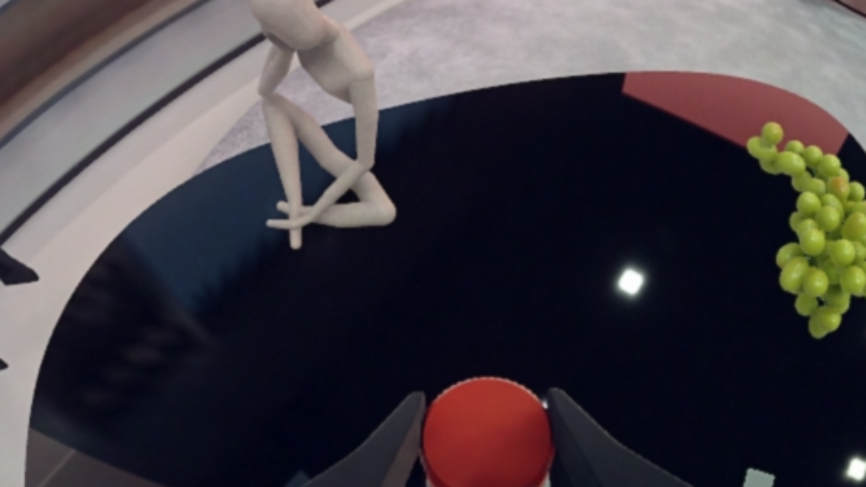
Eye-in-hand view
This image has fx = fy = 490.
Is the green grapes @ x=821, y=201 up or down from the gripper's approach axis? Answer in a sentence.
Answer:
It's down.
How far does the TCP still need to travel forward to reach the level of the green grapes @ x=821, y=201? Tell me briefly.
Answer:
0.224 m ahead.
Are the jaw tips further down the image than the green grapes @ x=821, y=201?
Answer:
Yes.
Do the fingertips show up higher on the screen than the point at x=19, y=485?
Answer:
Yes.
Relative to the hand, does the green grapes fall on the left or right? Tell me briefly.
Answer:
Right, no doubt.
